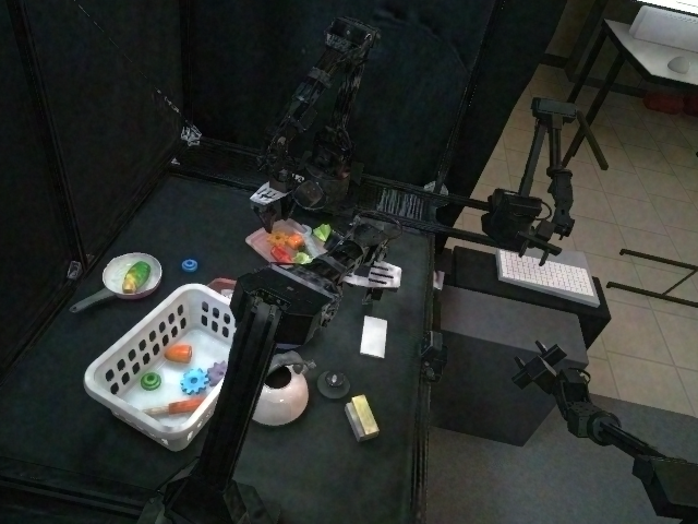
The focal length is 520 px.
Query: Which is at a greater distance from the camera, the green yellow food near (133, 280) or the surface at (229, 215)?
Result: The surface at (229, 215) is the farther one.
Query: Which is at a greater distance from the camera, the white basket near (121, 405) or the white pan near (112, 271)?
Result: The white pan is the farther one.
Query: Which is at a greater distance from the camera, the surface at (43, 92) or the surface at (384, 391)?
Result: The surface at (384, 391) is the farther one.
